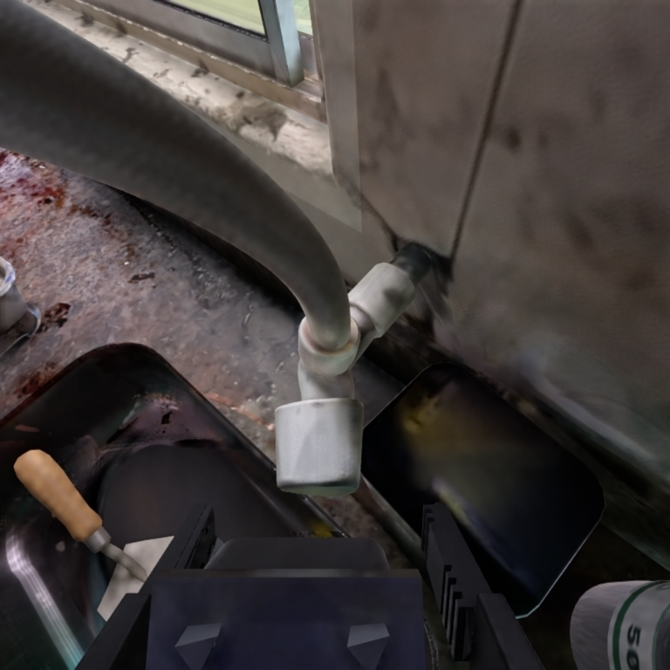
The white pipe fitting at pixel column 305, row 428 sits 174 millimetres from the camera.
The z-distance from the camera to the trowel at pixel column 128, row 572 is 413 millimetres.
Seen from the camera, pixel column 192, row 249 lies at a depth of 477 millimetres.
A straight line from the trowel at pixel column 128, row 572 to the white pipe fitting at pixel column 305, row 428 would be 384 millimetres long.
Depth comparison of pixel column 588, row 2 and pixel column 460, row 668: the farther is pixel column 460, row 668.
Of the two, pixel column 382, row 229 and pixel column 255, row 510, the one nearest the camera is pixel column 382, row 229.
Subtracting the depth of pixel column 386, row 8 from that of pixel column 381, row 238 gives 110 millimetres.
